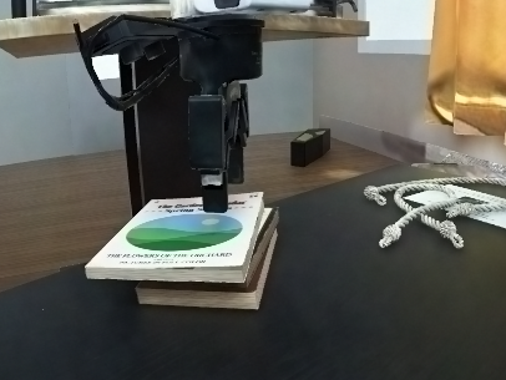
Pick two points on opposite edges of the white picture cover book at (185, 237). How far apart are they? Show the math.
Real size ≈ 13.6 cm
Endpoints: (113, 237), (256, 237)
Apparent size = 256 - 113 = 143 px
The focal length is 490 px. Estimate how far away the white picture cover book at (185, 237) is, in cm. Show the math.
Depth = focal length × real size / apparent size = 490 × 13.6 / 143 = 46.6 cm
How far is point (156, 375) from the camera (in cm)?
32.2
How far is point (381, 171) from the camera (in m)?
0.871
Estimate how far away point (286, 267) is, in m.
0.489
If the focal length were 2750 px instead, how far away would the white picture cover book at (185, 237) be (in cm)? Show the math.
Depth = focal length × real size / apparent size = 2750 × 13.6 / 143 = 261.5 cm
